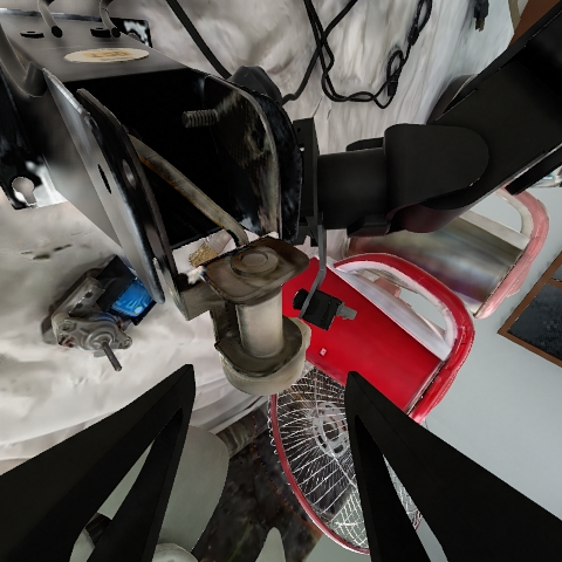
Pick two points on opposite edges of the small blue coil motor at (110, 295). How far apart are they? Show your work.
Actual size ≈ 7.4 cm
Opposite edges: (82, 349), (126, 265)
Apparent size = √((126 − 82)² + (349 − 265)²) = 95 px
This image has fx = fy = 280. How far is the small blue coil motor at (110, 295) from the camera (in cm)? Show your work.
Depth = focal length × actual size ÷ apparent size = 280 × 7.4 ÷ 95 = 21.8 cm
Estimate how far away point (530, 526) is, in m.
0.042
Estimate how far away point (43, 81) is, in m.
0.085
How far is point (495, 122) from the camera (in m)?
0.173
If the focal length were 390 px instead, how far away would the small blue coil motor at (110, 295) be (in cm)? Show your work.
Depth = focal length × actual size ÷ apparent size = 390 × 7.4 ÷ 95 = 30.4 cm
